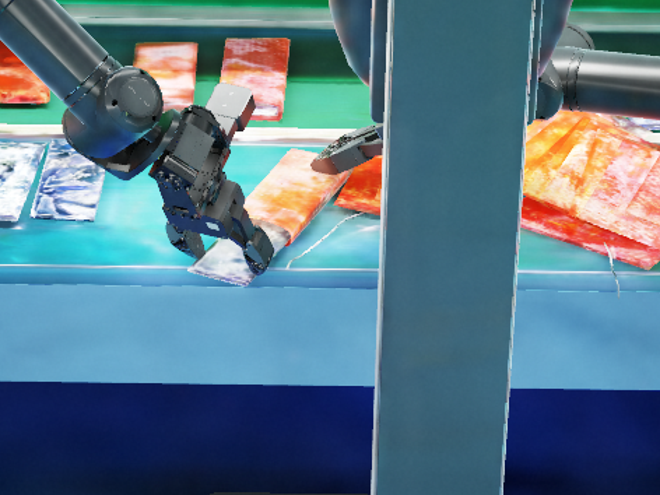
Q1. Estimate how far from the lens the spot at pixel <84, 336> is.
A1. Roughly 4.50 meters.

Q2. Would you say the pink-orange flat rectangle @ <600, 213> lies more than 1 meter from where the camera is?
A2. Yes.

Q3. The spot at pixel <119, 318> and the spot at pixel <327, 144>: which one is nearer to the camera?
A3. The spot at pixel <327, 144>.

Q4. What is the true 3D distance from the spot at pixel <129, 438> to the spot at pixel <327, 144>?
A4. Roughly 0.85 meters.

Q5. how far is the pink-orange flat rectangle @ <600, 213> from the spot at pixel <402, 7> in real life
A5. Roughly 0.65 meters.

